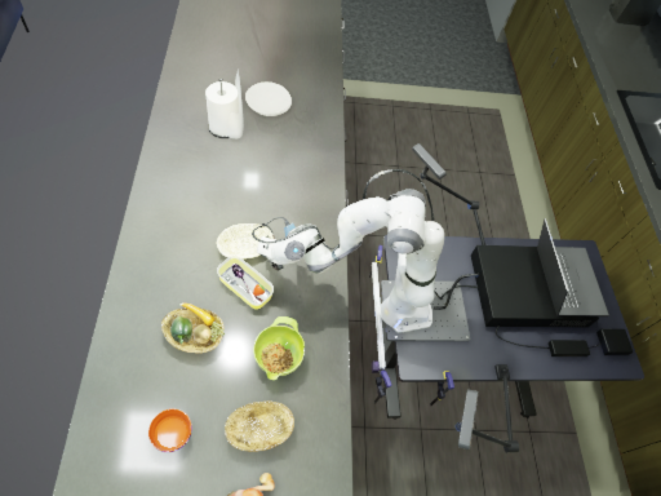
(1) how far away is the white paper towel roll at (227,94) from the camera in this shot
Roughly is fine.
Solution: 8 feet
(2) How far from the camera would you say the tan basket at (271,421) is? Roughly is fine.
Solution: 6 feet
(3) How far apart, point to point, are the green bowl at (287,337) and the tan basket at (271,421)? Roughly is fine.
Solution: 1 foot
